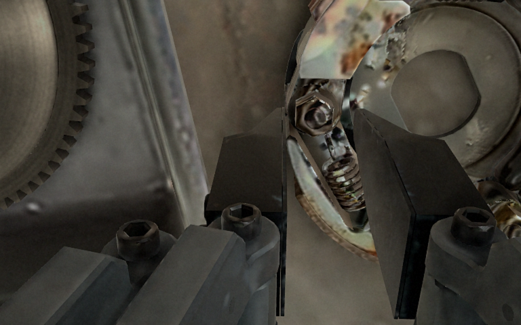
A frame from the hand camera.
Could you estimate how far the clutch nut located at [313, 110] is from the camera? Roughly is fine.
Around 13 cm.
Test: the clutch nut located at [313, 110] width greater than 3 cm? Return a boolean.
False
